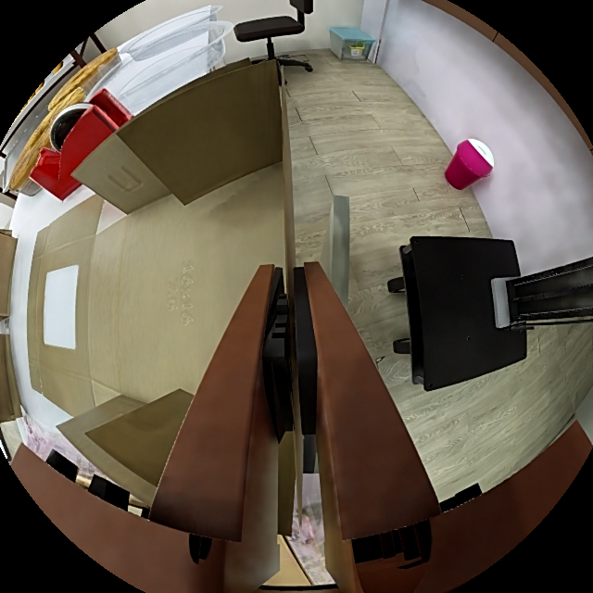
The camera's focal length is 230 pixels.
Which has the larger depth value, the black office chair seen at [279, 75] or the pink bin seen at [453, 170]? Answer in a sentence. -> Out of the black office chair seen at [279, 75] and the pink bin seen at [453, 170], the one further from the camera is the black office chair.
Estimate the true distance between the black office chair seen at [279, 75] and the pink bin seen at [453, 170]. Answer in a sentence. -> The estimated distance from the pink bin seen at [453, 170] to the black office chair seen at [279, 75] is 1346 millimeters.
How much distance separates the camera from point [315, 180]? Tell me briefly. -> Point [315, 180] has a depth from the camera of 1064 millimeters.
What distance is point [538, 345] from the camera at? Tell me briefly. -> The camera is separated from point [538, 345] by 895 millimeters.
